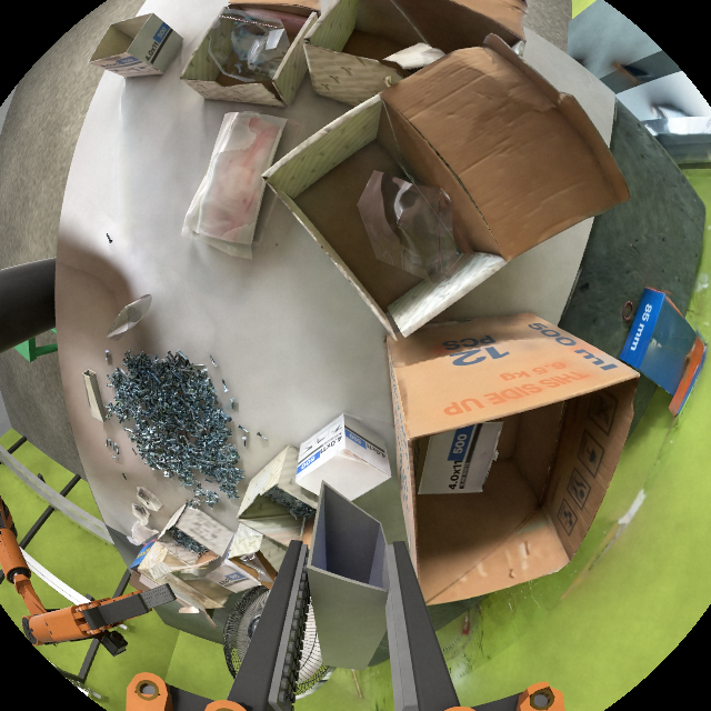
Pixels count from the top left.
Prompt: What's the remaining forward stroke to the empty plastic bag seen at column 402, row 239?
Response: 224 millimetres

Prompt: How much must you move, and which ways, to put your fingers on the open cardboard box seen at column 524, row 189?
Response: 152 millimetres right / 209 millimetres up / 140 millimetres forward

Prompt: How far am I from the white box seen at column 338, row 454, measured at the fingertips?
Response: 268 millimetres

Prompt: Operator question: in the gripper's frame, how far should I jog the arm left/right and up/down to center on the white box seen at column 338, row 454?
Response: 19 millimetres left / 78 millimetres down

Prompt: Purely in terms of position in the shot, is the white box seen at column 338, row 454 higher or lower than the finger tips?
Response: higher

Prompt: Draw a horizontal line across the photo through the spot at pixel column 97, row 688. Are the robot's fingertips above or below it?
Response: above

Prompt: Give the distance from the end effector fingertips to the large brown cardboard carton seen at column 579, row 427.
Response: 300 millimetres

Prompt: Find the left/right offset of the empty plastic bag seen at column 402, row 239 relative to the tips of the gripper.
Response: 52 millimetres right

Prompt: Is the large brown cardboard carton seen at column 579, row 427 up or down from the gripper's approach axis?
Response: down

